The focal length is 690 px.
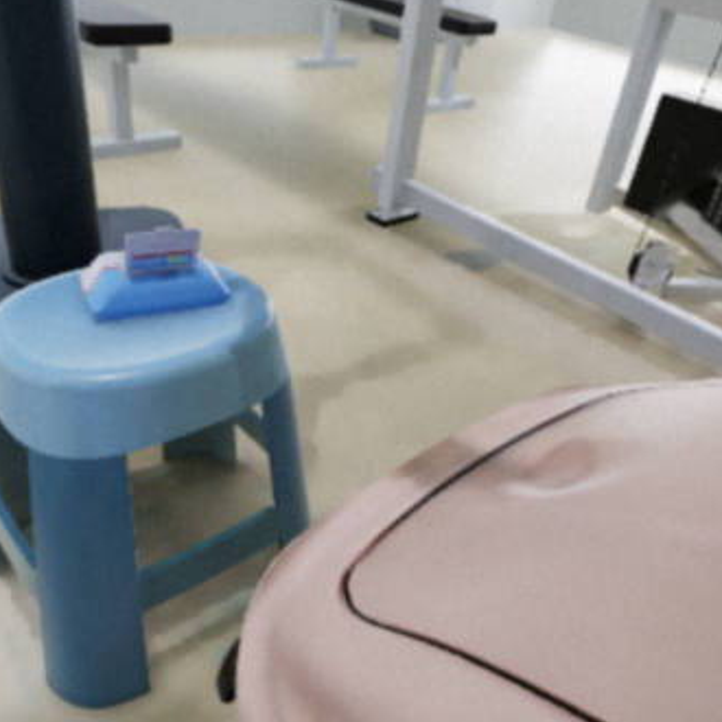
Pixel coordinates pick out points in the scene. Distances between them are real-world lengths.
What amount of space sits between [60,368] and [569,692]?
0.61m

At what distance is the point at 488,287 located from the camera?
2.01m

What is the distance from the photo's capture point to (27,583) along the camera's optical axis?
84.4 centimetres

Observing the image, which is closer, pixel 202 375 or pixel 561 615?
pixel 561 615

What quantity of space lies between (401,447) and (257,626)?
992 mm

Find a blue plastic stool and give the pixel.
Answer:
(187, 390)

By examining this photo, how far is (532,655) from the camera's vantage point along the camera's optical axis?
0.929 ft

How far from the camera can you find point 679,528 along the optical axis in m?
0.34

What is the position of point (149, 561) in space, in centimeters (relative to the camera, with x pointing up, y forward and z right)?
(-31.4, 107.3, -32.6)

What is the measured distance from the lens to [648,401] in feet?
1.78

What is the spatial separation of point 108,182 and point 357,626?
2.24 metres

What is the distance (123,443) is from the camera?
0.74 metres

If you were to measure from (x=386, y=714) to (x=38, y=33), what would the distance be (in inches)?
41.76

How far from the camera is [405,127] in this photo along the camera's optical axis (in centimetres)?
215.5

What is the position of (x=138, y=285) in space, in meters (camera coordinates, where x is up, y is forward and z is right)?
(0.084, 0.814, -0.255)

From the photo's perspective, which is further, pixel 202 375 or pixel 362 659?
pixel 202 375

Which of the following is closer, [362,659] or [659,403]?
[362,659]

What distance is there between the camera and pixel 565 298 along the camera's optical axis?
201.2 cm
